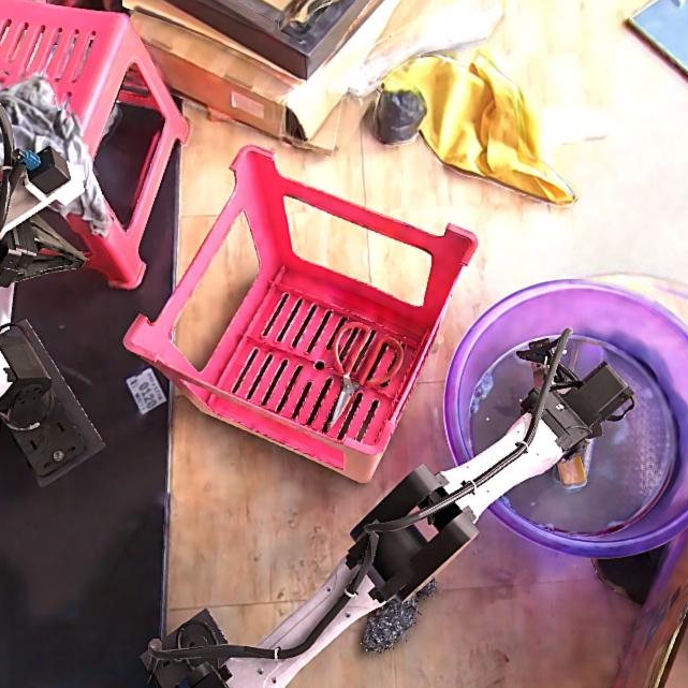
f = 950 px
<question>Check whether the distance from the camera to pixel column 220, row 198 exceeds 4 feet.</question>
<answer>yes</answer>
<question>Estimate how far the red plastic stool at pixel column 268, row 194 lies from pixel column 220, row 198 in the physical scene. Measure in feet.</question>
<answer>0.8 feet</answer>
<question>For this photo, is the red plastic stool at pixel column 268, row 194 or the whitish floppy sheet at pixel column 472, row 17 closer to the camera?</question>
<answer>the red plastic stool</answer>
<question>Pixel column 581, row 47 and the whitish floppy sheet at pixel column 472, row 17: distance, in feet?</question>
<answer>0.7 feet</answer>
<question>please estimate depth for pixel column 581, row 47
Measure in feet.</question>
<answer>5.4 feet</answer>
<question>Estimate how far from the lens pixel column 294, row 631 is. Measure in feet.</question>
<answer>3.4 feet</answer>
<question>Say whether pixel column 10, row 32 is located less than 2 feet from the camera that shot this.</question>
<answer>no</answer>
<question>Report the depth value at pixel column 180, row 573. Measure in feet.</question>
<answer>4.4 feet</answer>
